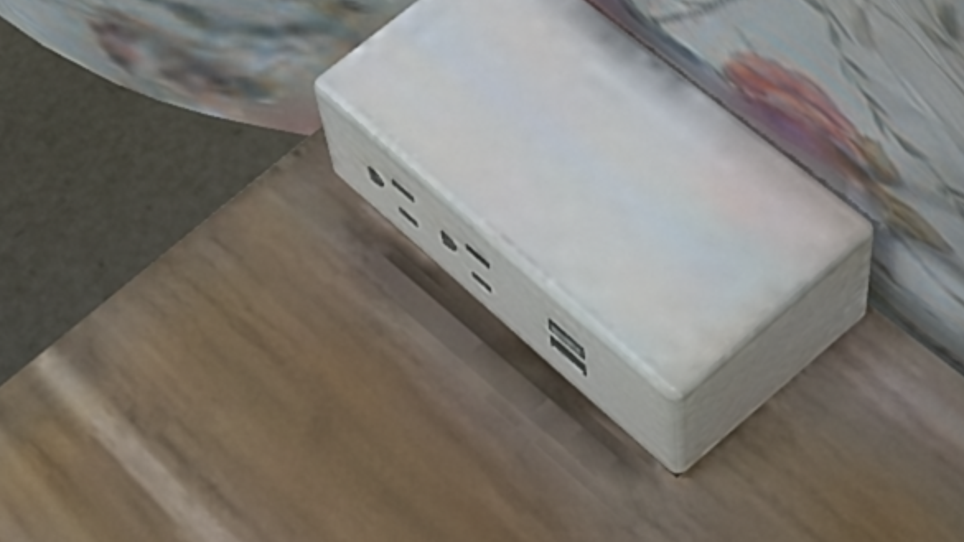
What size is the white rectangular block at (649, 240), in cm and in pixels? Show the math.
True size ≈ 14.4 cm
Edges: (398, 16), (797, 372)
Size in pixels = √((797 - 398)² + (372 - 16)²) = 535 px
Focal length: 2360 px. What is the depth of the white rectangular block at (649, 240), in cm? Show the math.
Distance = focal length · true size / size in pixels = 2360 · 14.4 / 535 = 63.5 cm
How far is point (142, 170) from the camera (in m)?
1.768
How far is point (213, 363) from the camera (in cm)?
65.5
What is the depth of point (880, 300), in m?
0.662
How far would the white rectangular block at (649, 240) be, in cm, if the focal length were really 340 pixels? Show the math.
Distance = focal length · true size / size in pixels = 340 · 14.4 / 535 = 9.2 cm
